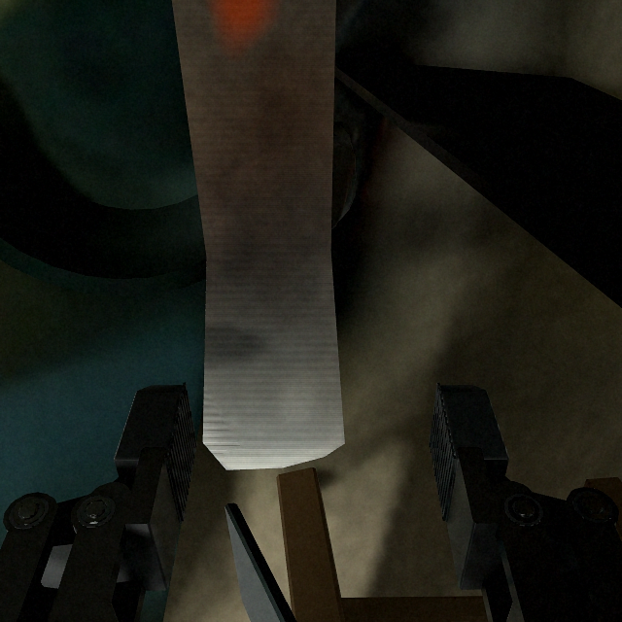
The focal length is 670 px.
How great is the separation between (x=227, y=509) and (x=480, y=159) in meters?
0.174

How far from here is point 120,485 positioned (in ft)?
0.333

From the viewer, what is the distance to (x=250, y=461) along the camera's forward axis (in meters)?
0.160

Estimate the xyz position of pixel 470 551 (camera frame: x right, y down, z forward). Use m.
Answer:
(0.024, 0.037, 0.101)

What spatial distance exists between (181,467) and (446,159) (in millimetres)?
211

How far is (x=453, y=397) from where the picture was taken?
11.7 centimetres

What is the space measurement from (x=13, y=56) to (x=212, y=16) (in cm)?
5.1

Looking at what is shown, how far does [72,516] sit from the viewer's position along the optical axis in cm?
9.7

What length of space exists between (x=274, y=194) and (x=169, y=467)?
0.175 ft

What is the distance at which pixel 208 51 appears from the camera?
0.367ft

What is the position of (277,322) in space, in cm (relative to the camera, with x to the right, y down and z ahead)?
(-0.7, 0.2, 14.1)

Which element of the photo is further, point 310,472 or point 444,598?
point 310,472

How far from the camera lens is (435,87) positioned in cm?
40.6

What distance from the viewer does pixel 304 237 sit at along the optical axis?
13.2 cm

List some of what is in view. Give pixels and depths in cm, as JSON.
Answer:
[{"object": "long grey strip", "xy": [259, 587], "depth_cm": 18.5}, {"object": "flat ridged blade", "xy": [240, 100], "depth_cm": 11.7}]

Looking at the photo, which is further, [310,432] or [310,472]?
[310,472]

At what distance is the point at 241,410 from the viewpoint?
0.498 ft

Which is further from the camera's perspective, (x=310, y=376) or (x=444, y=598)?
(x=444, y=598)
